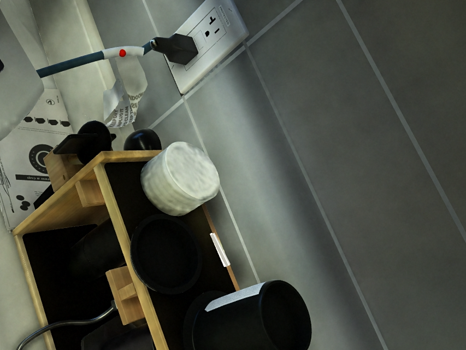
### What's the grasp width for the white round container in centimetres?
7.6 cm.

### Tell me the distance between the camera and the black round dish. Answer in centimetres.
44.3 cm.

